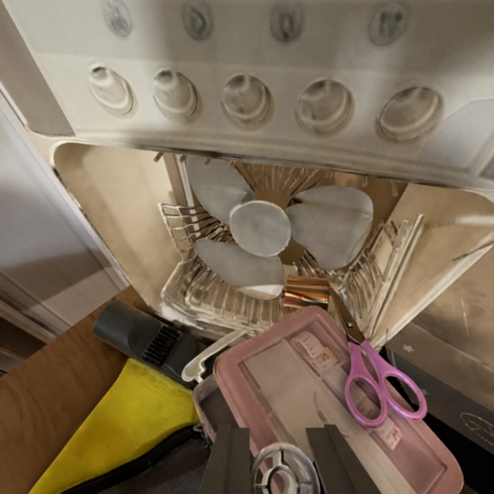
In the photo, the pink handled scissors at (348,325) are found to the right of the gripper.
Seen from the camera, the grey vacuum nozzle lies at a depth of 23 cm.
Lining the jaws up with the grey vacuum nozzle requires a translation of 10 cm to the left and 0 cm up.
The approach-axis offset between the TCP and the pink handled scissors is 9 cm.
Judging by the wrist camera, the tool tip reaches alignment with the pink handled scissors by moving up.
